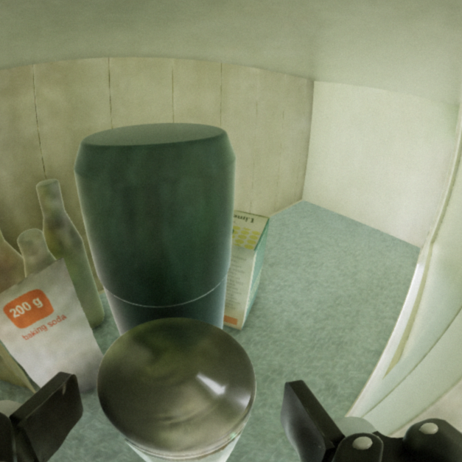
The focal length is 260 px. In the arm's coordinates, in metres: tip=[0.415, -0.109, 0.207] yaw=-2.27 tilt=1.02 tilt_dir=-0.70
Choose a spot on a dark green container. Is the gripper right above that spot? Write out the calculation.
Dark green container: pixel (180, 255)
Spot straight below the gripper: (192, 449)
Gap right in the image ≈ -0.001 m
Gap up in the image ≈ 0.046 m
Image right, in the arm's axes = (cos(yaw), sin(yaw)) = (cos(-2.27), sin(-2.27)) = (-0.644, -0.765)
Image up, in the arm's axes = (-sin(yaw), cos(yaw)) = (0.765, -0.644)
Move = gap right × image right + gap up × image up = -0.001 × (-0.644, -0.765) + 0.046 × (0.765, -0.644) = (0.036, -0.029) m
Goal = tip + move = (0.415, -0.109) + (0.036, -0.029) = (0.451, -0.138) m
Distance to move = √(0.036² + (-0.029)²) = 0.046 m
Lined up (within 0.02 m)? 0.046 ≥ 0.02, so no
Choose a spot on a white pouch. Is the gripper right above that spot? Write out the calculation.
White pouch: pixel (51, 311)
Spot straight below the gripper: (192, 449)
Gap right in the image ≈ -0.093 m
Gap up in the image ≈ 0.051 m
Image right, in the arm's axes = (cos(yaw), sin(yaw)) = (cos(-2.27), sin(-2.27)) = (-0.644, -0.765)
Image up, in the arm's axes = (-sin(yaw), cos(yaw)) = (0.765, -0.644)
Move = gap right × image right + gap up × image up = -0.093 × (-0.644, -0.765) + 0.051 × (0.765, -0.644) = (0.099, 0.038) m
Goal = tip + move = (0.415, -0.109) + (0.099, 0.038) = (0.514, -0.071) m
Distance to move = √(0.099² + 0.038²) = 0.106 m
Lined up (within 0.02 m)? 0.106 ≥ 0.02, so no
